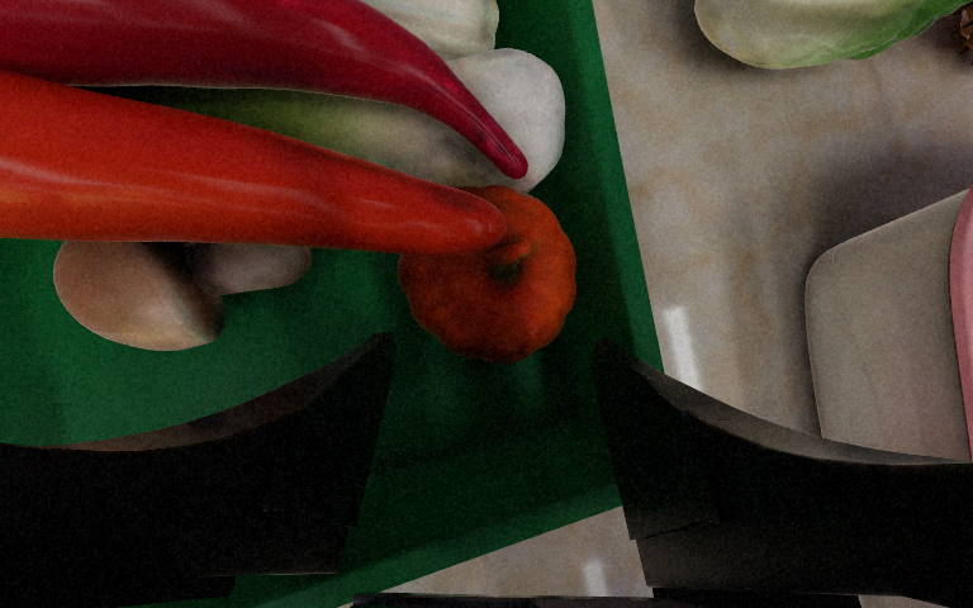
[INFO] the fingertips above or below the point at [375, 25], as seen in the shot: Below
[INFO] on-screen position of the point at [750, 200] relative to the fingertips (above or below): Above
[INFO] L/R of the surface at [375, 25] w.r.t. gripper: Left
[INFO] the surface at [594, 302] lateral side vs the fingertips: Right
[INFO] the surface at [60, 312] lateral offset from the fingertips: Left 184 mm
